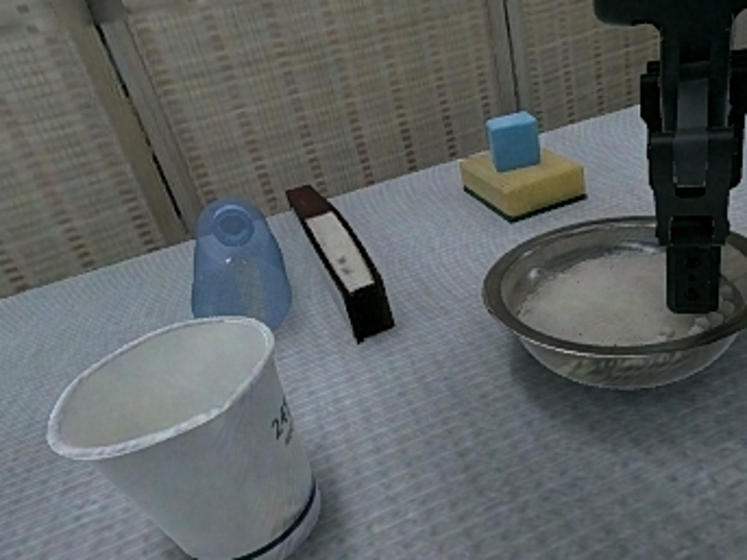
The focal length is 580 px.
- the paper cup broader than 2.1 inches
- yes
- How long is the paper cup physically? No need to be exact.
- 4 inches
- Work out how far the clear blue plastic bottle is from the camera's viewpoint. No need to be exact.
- 14 inches
